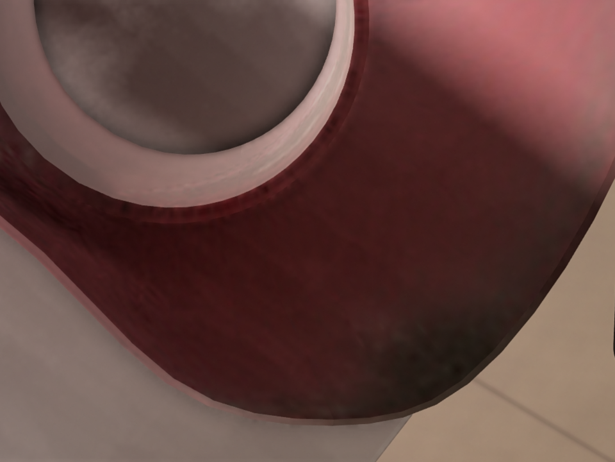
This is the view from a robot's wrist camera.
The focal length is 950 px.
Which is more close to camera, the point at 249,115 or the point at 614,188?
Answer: The point at 249,115 sits closer.
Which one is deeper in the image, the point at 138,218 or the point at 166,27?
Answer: The point at 166,27, I'd say.
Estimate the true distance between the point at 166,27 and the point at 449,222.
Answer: Estimated: 50 millimeters.
